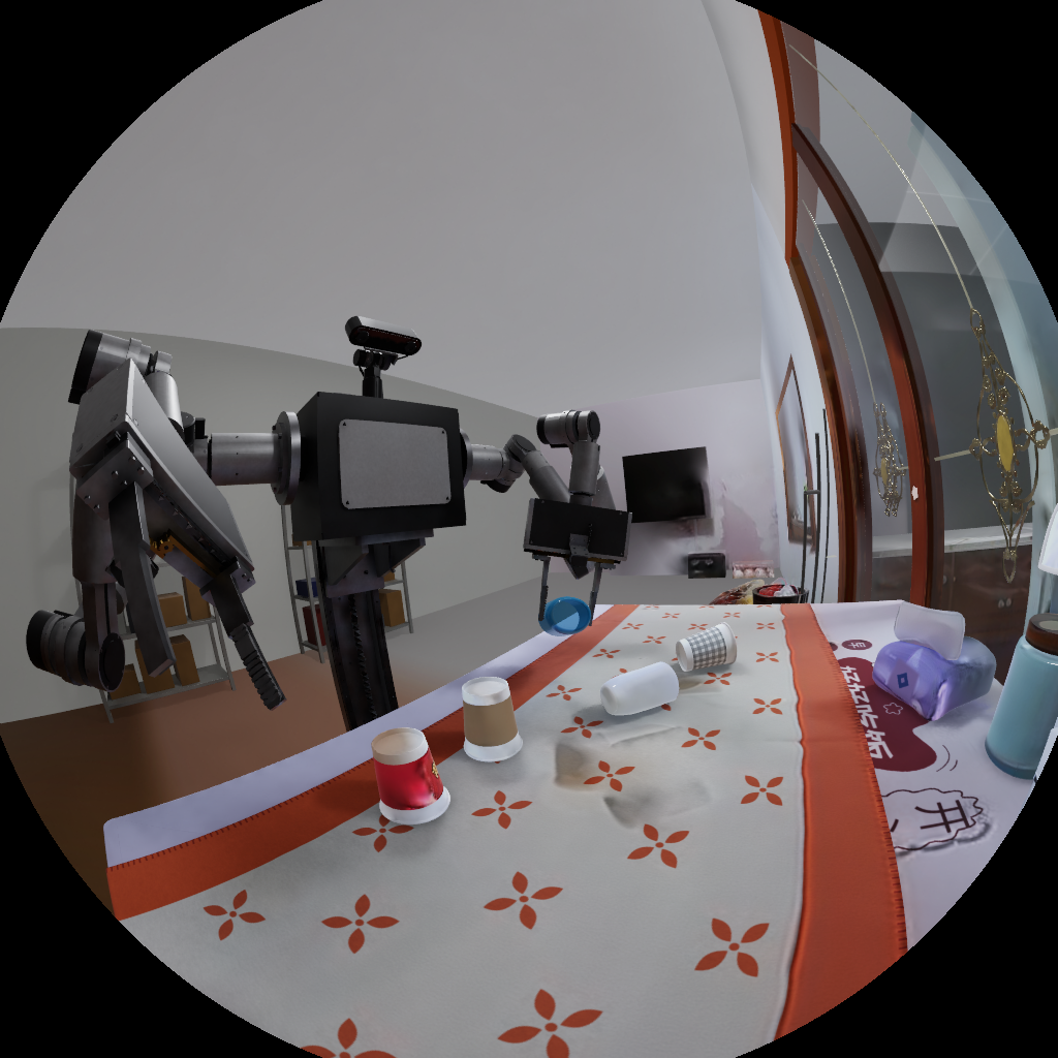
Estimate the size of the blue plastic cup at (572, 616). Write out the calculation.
Physical size ≈ 6.8 cm
Endpoints: (544, 616), (590, 616)
Apparent size = 590 - 544 = 46 px
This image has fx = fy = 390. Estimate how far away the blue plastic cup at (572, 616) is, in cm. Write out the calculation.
Distance from the camera = focal length * physical size / apparent size = 390 * 6.8 / 46 = 57.7 cm
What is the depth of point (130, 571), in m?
0.099
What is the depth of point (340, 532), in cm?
54.5
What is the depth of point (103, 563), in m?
0.191
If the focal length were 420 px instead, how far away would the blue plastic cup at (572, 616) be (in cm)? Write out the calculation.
Distance from the camera = focal length * physical size / apparent size = 420 * 6.8 / 46 = 62.1 cm
